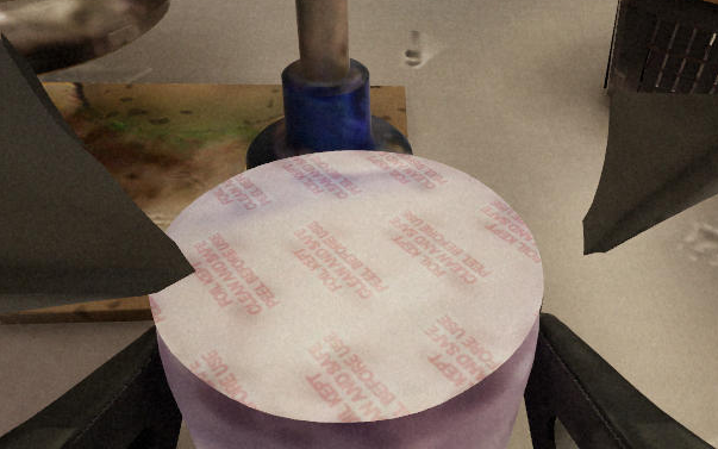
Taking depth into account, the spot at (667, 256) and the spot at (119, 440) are 0.235 meters apart.
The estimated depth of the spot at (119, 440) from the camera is 0.083 meters.
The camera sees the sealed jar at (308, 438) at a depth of 0.071 meters.
